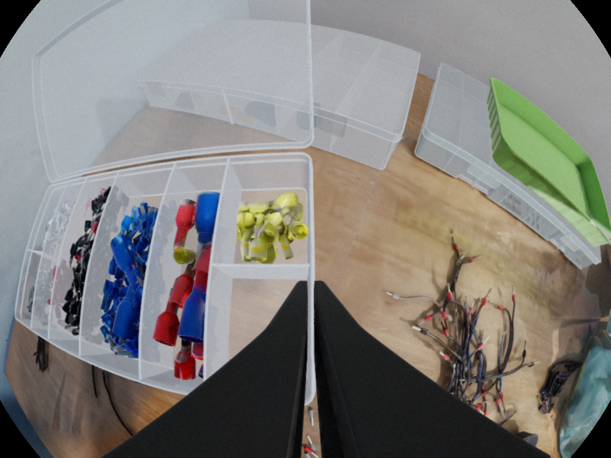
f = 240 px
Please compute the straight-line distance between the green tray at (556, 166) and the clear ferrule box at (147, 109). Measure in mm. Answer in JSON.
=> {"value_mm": 458}
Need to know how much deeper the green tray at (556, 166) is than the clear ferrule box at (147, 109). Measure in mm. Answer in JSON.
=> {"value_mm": 101}
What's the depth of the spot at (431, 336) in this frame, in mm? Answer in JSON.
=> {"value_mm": 161}
